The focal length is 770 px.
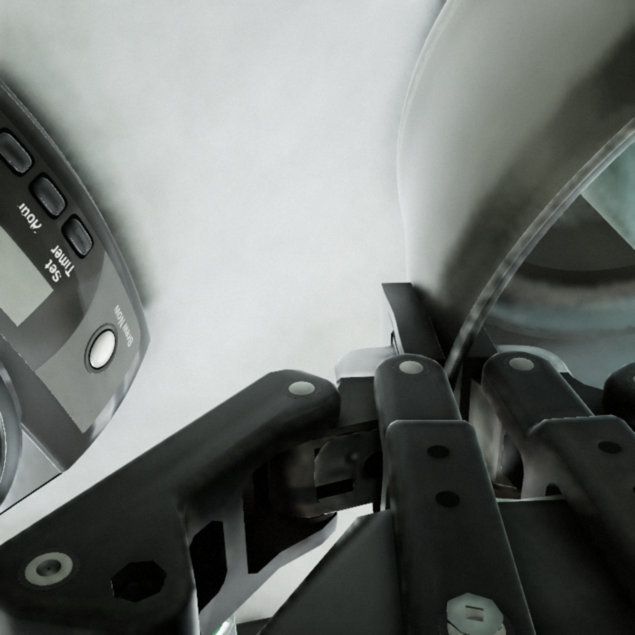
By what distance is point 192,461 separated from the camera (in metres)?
0.10

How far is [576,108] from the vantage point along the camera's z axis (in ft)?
0.38

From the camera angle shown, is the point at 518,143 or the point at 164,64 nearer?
the point at 518,143

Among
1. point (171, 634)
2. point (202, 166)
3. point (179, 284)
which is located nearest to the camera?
point (171, 634)

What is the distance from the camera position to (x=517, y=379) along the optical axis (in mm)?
122

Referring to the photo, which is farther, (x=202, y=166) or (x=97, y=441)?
(x=97, y=441)

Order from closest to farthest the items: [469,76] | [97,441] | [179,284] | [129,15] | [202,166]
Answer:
[469,76] → [129,15] → [202,166] → [179,284] → [97,441]

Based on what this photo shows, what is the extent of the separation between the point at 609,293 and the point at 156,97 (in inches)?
6.70

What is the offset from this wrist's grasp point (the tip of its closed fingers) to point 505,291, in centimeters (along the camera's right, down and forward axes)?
(4.2, -1.0, 9.0)

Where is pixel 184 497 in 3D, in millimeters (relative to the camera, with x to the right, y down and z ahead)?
(-16, 22, 95)

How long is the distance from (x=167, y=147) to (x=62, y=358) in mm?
65

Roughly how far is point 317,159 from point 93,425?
0.10 meters

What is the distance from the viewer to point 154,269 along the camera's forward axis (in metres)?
0.24

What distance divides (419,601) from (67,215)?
0.511 ft

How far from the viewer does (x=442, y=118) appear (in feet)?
0.52

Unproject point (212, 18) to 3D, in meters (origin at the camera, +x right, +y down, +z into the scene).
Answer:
(-0.026, -0.073, 0.187)

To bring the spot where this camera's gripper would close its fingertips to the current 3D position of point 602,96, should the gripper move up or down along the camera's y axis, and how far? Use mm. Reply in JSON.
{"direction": "up", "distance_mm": 34}

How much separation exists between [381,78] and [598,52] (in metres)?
0.10

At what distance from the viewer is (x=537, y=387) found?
0.12m

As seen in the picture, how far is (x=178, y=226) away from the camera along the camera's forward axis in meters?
0.23

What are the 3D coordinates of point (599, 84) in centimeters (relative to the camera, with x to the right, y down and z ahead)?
(4.2, -3.4, 11.3)

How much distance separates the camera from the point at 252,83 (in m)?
0.20

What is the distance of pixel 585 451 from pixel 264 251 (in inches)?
6.26

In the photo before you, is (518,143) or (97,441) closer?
(518,143)

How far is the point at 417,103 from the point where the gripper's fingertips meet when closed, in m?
0.05

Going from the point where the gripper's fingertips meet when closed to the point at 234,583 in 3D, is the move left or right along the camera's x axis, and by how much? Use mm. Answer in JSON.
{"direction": "left", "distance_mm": 34}

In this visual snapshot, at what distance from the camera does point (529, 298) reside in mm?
266
